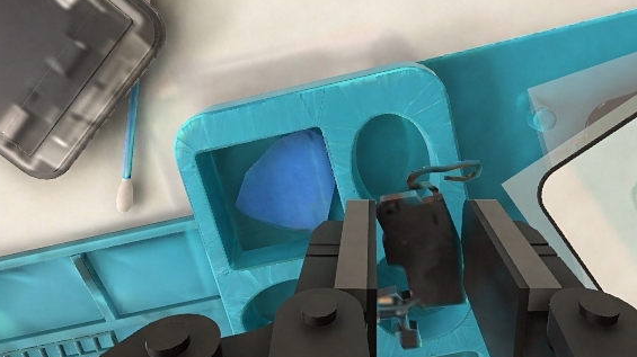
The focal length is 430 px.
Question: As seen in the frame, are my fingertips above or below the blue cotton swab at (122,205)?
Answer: In the frame, the fingertips are below the blue cotton swab at (122,205).

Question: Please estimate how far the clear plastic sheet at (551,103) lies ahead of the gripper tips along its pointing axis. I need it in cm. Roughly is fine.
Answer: The fingertips would come level with the clear plastic sheet at (551,103) after a forward move of 5 cm.

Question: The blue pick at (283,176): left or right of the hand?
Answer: With respect to the fingers, the blue pick at (283,176) is located on the left.

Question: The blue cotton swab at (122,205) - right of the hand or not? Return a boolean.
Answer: False

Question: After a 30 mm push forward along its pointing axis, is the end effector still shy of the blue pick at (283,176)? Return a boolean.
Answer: True

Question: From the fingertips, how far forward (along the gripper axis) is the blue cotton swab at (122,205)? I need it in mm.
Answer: The fingertips would come level with the blue cotton swab at (122,205) after a forward move of 50 mm.

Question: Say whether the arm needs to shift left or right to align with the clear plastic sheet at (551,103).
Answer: Compared with the jaws, the clear plastic sheet at (551,103) is off to the right.

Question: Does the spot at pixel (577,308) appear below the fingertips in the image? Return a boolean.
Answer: True.

